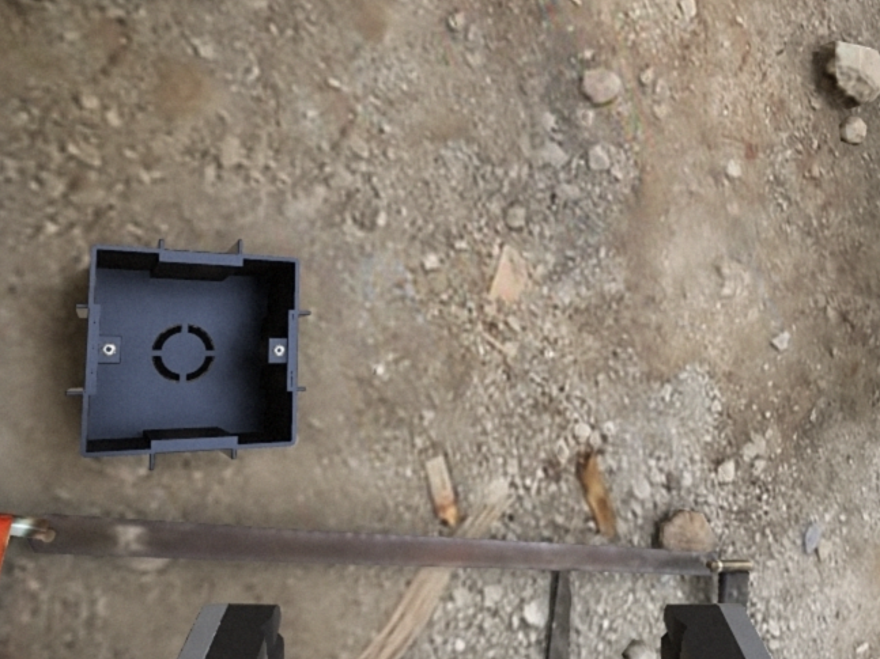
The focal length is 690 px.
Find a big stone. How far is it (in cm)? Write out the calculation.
Position in the image: (854, 63)
Edge pixels: (853, 43), (853, 107)
Size in pixels = 107 − 43 = 64 px
Actual size ≈ 3.9 cm
Distance = focal length × actual size / size in pixels = 690 × 3.9 / 64 = 42.0 cm
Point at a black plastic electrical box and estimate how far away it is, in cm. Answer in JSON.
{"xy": [135, 420], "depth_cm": 25.1}
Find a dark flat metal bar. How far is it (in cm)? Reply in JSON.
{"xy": [558, 629], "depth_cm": 32.1}
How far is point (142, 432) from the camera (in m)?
0.252
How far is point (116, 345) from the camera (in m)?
0.213
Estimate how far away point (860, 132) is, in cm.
43.4
